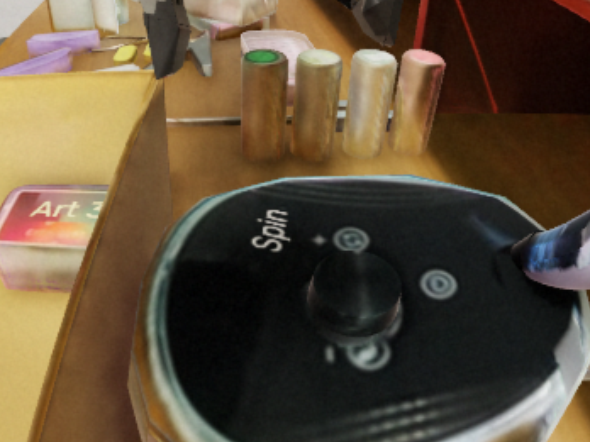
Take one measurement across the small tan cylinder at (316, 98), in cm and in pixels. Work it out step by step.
Actual size ≈ 8.2 cm
Endpoints: (313, 160), (320, 49)
Size in the image = √((320 - 313)² + (160 - 49)²) = 111 px
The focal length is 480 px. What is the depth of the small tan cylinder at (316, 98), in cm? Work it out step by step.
Depth = focal length · actual size / size in the image = 480 · 8.2 / 111 = 35.5 cm
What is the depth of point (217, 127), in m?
0.396
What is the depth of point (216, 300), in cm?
13.9
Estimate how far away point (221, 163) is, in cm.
35.6
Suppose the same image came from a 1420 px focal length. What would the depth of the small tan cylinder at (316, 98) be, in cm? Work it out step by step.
Depth = focal length · actual size / size in the image = 1420 · 8.2 / 111 = 104.9 cm
